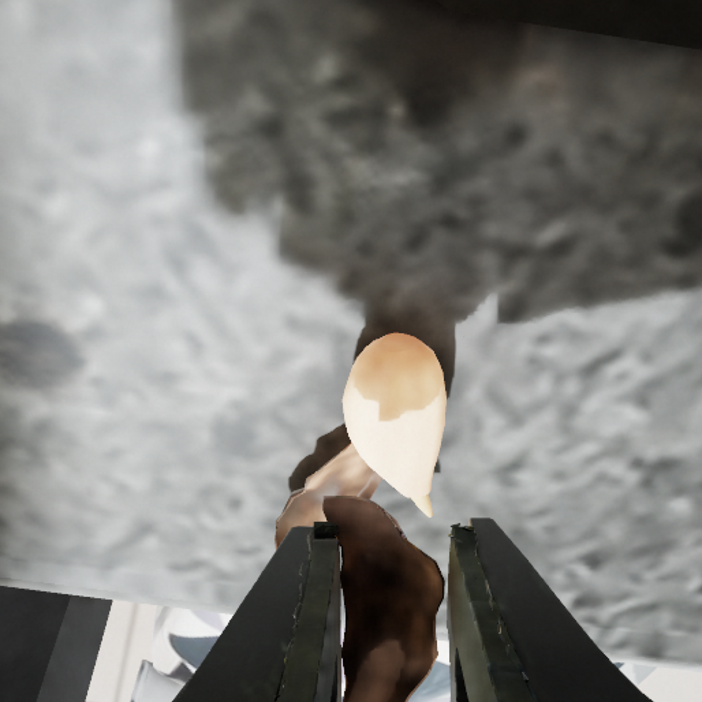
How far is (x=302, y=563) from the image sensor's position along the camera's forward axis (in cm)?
8.5

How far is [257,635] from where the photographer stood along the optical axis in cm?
7.1

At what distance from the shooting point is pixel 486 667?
6.4cm

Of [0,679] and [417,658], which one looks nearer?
[417,658]

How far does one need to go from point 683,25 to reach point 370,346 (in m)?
0.055

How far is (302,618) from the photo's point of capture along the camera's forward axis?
2.91 inches

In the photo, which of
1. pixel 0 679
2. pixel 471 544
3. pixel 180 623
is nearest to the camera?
pixel 471 544

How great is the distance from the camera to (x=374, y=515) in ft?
0.301

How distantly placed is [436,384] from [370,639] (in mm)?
35

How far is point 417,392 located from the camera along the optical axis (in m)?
0.115

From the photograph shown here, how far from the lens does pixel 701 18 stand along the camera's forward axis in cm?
10.0

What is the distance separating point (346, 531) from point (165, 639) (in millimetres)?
577

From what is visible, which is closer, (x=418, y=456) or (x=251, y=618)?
(x=251, y=618)

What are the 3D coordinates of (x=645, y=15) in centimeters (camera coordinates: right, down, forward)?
(3.4, -3.8, 9.9)

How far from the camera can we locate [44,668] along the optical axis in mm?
476

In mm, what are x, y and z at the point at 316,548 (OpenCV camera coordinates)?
(-4, 20, 89)
